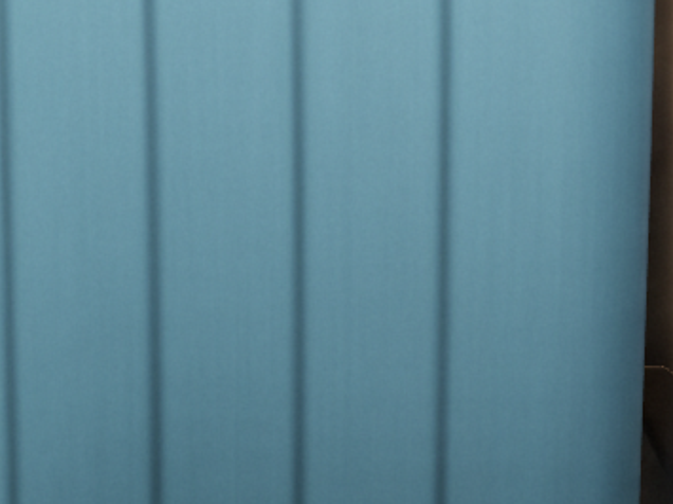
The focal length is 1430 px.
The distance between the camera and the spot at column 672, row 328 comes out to 132 mm.
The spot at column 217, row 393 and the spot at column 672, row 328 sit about 60 mm from each other.
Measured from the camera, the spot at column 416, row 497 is 86 mm away.
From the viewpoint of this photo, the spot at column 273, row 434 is 85 mm away.
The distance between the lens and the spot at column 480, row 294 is 84 mm.
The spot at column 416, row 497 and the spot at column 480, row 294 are 13 mm apart.
